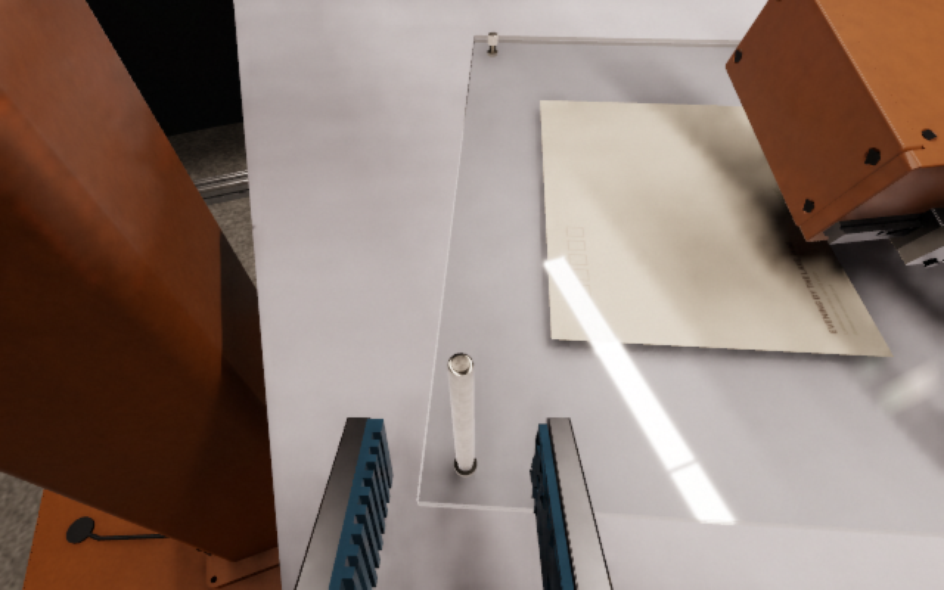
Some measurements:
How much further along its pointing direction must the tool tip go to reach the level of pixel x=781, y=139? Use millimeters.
Around 101 millimeters.
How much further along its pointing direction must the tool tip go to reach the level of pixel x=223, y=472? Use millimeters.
Around 126 millimeters.
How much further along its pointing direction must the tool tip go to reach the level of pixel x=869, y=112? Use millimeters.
Around 71 millimeters.
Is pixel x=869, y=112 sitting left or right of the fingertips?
Right.
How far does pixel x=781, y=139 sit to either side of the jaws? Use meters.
Right 0.119 meters.
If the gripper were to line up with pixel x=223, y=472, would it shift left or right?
Left.
